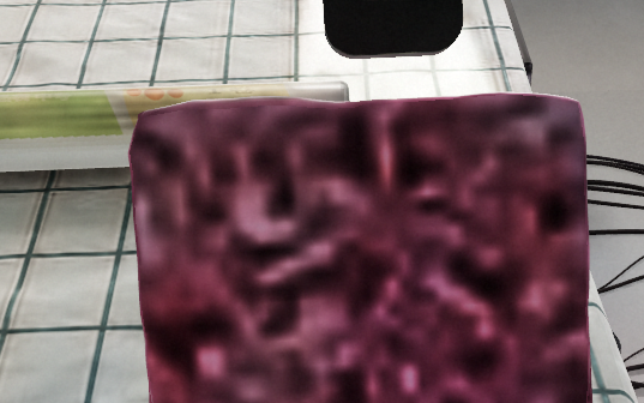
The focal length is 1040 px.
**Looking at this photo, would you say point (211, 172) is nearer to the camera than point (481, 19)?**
Yes

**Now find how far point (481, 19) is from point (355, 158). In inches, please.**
~19.5 in

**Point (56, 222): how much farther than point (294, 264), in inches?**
13.2 in more distance.

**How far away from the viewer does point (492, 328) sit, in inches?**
The camera is 5.4 in from point (492, 328).

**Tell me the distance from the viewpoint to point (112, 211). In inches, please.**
Roughly 18.8 in.

